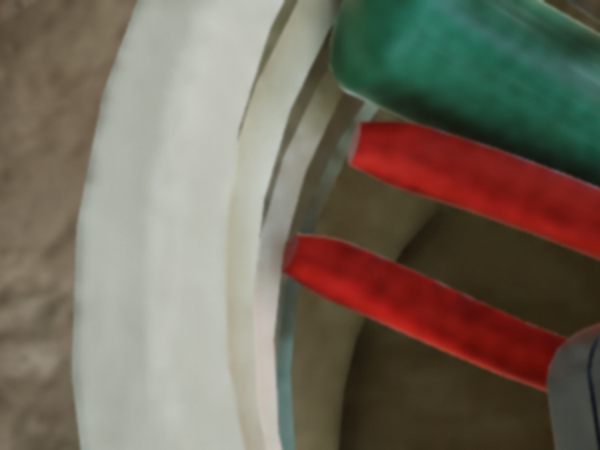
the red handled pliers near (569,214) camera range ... 7.1 inches.
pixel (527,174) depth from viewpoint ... 7.0 inches.
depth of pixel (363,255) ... 7.5 inches.
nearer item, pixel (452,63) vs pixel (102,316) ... Pixel (102,316).
